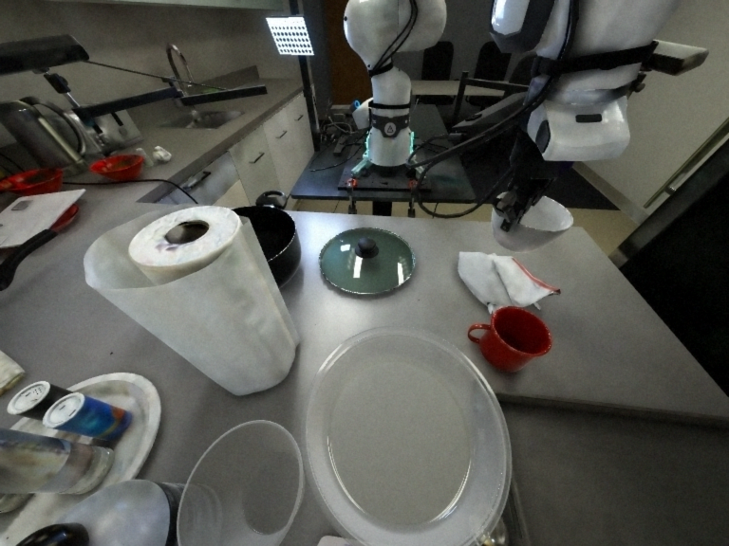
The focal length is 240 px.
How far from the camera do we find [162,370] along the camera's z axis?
0.43 meters

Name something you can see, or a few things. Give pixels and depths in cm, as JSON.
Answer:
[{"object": "blue salt shaker", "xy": [96, 418], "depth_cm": 32.5}, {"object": "white paper towel roll", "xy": [229, 333], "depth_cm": 27.8}, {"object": "kettle", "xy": [19, 120], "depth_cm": 83.1}, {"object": "clear plastic bowl", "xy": [399, 396], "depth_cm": 37.9}]

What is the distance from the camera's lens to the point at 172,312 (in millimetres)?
227

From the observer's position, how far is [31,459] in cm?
25.5

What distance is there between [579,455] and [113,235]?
0.65 meters

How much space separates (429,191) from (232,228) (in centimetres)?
66.3

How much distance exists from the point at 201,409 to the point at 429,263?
1.795 feet

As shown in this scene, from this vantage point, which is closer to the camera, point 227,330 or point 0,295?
point 227,330

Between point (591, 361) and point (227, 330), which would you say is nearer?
point (227, 330)

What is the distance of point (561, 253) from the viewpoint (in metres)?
0.64

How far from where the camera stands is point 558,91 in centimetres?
23.8

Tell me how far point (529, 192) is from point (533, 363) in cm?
30.3

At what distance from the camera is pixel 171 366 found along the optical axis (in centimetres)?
43.6

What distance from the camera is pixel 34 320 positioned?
1.657ft

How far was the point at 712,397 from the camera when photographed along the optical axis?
1.292 ft

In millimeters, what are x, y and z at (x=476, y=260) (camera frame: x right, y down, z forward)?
(271, -31, 575)

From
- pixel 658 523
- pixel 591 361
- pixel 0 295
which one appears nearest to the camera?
pixel 658 523

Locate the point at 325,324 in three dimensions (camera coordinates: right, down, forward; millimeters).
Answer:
(-81, 107, 493)
